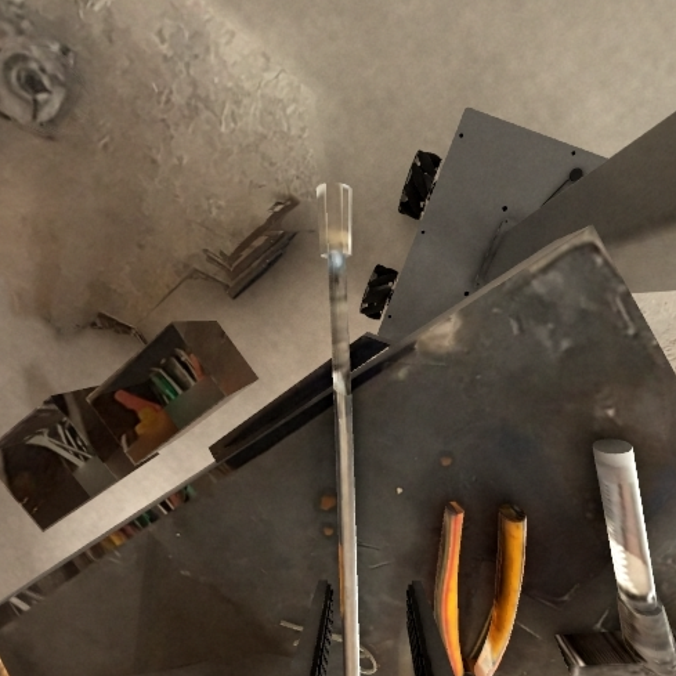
In this picture, how far from the camera is the surface at column 647, row 169? Answer: Roughly 0.268 m.
Who's closer to the camera, the surface at column 165, row 358 or the long metal rod at pixel column 339, row 194? Answer: The long metal rod at pixel column 339, row 194.
Range to the orange handled pliers at pixel column 503, row 622? Answer: Roughly 0.170 m.
How far is the open storage box at pixel column 170, row 375 from where the picture was taken? Answer: Roughly 0.546 m.
what is distance between the orange handled pliers at pixel column 503, row 622 and the surface at column 79, row 126 Answer: Roughly 1.814 m.
How far is the surface at column 166, row 379 from me, looking through this camera? Answer: Roughly 0.549 m.
How far back from the lens is the surface at column 426, row 231? Answer: Roughly 0.748 m.
How much distance separates the camera from the surface at column 79, row 126? Answer: Roughly 1.278 m.
